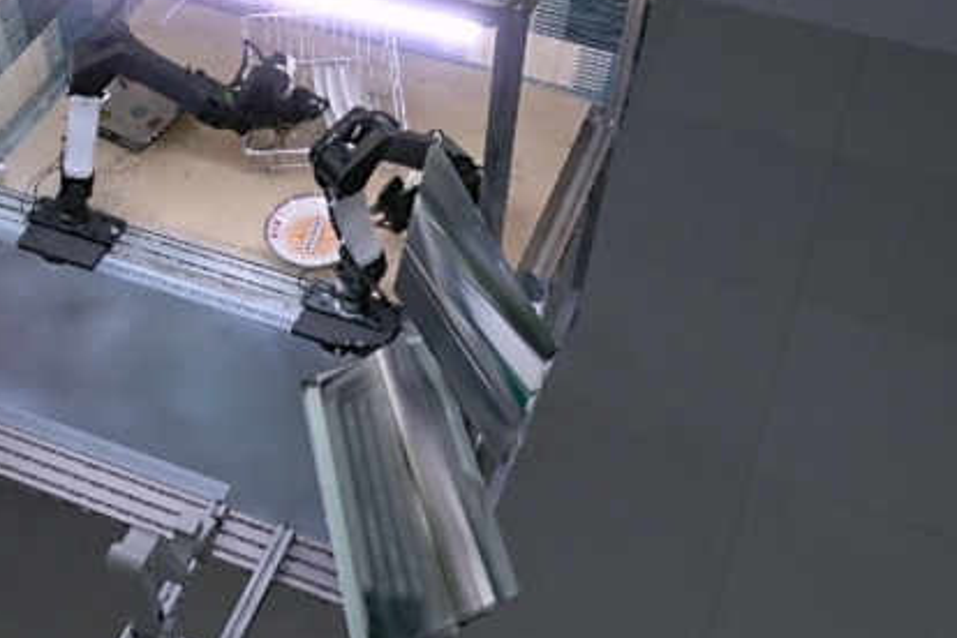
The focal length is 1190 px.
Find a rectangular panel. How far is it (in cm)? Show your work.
Position in the image: (419, 558)
Opposite edges: (328, 531), (483, 480)
Apparent size = √((483 − 328)² + (531 − 480)²) = 163 px
Physical size ≈ 22.0 cm
Depth = focal length × physical size ÷ apparent size = 1190 × 22.0 ÷ 163 = 160.6 cm
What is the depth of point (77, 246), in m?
2.360
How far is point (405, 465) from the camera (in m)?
1.606
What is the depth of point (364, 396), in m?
1.697
